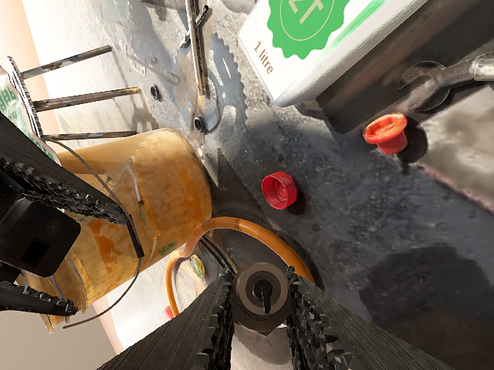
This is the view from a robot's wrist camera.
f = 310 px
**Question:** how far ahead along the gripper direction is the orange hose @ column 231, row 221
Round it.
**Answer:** 28 cm forward.

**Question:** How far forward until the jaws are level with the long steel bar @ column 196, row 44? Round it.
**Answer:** Around 34 cm forward.

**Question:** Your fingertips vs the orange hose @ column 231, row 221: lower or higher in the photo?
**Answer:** In the photo, the fingertips appear lower than the orange hose @ column 231, row 221.

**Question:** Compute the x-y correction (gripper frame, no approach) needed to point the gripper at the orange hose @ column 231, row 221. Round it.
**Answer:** To center the orange hose @ column 231, row 221 on the tool axis, the gripper moves 2 cm left and 11 cm down.

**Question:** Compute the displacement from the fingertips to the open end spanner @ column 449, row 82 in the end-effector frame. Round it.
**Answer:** Go 13 cm right, 6 cm up and 13 cm forward.

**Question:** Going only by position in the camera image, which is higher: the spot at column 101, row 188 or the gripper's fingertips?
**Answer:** In the camera image, the spot at column 101, row 188 appears higher than the gripper's fingertips.

